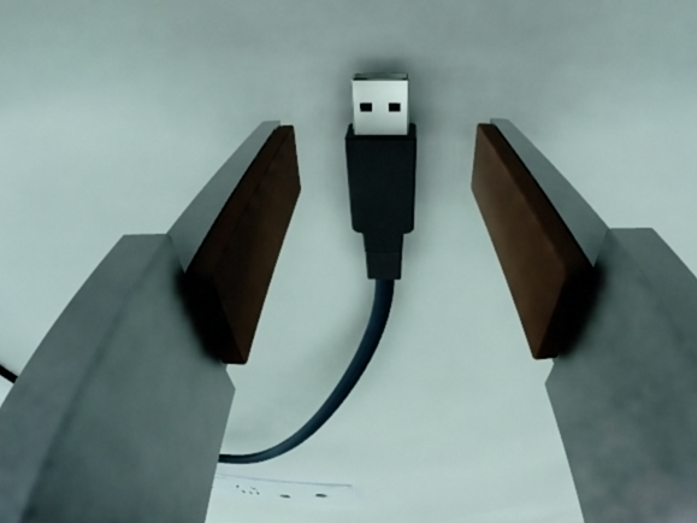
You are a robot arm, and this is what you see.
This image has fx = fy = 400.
[INFO] spatial distance the black usb cable at pixel (374, 330) to the white power strip at pixel (248, 485): 232 millimetres.
[INFO] the black usb cable at pixel (374, 330) distance from viewpoint: 126 millimetres.
[INFO] the usb plug breadth: 15 millimetres.
[INFO] which farther the white power strip vs the usb plug: The white power strip.
